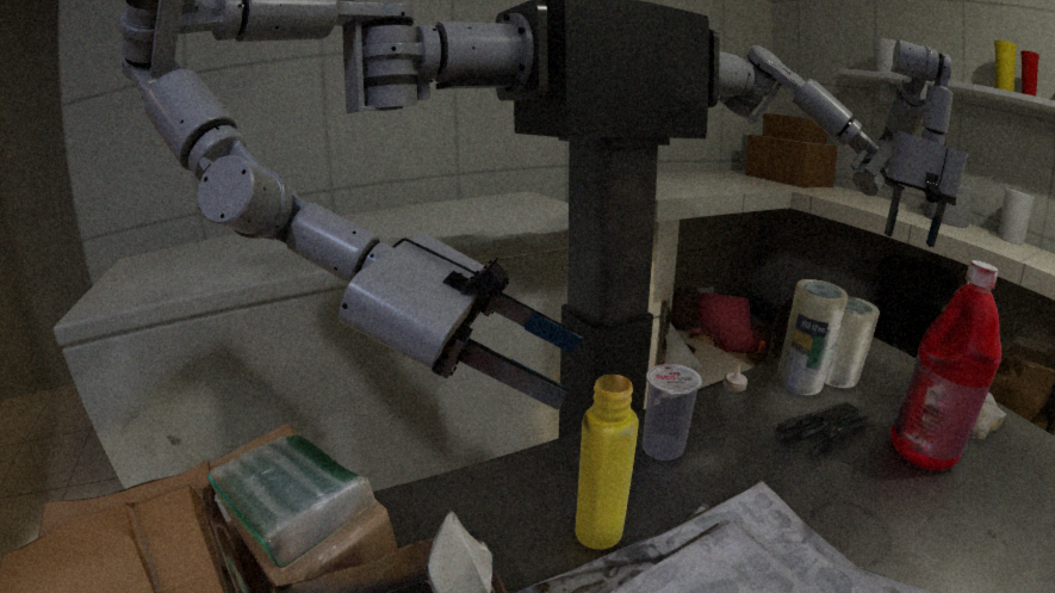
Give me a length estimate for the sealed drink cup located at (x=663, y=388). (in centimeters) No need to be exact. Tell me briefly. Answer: Around 13 centimetres long.
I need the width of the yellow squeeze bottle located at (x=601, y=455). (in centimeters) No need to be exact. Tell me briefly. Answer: roughly 5 centimetres
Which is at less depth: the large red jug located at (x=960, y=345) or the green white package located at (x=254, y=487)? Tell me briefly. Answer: The green white package is closer.
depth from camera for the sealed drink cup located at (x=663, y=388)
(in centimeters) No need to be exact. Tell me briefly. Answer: About 61 centimetres from the camera.
